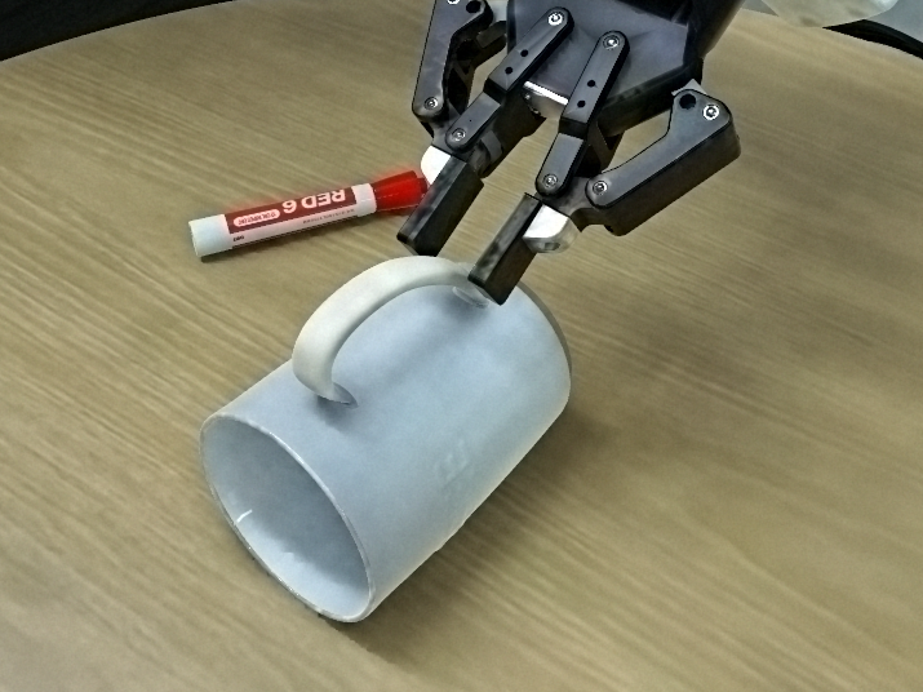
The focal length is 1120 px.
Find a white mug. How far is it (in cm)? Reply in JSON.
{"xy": [426, 443], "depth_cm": 38.8}
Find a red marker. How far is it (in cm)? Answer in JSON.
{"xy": [248, 223], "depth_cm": 55.7}
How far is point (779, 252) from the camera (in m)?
0.593
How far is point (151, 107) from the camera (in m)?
0.653
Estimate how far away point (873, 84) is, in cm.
73.0
